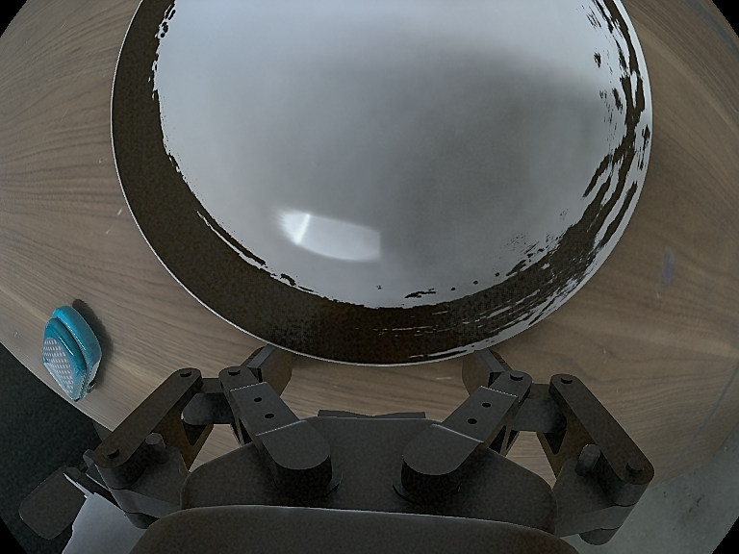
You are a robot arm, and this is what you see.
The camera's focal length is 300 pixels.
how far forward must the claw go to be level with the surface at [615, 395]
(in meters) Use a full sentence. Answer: Along the gripper's pointing direction, the surface at [615, 395] lies ahead of the fingertips by 0.006 meters.
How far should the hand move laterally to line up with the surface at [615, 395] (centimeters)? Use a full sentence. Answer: I need to move sideways to line up with the surface at [615, 395], and the move is 17.1 centimeters to the right.
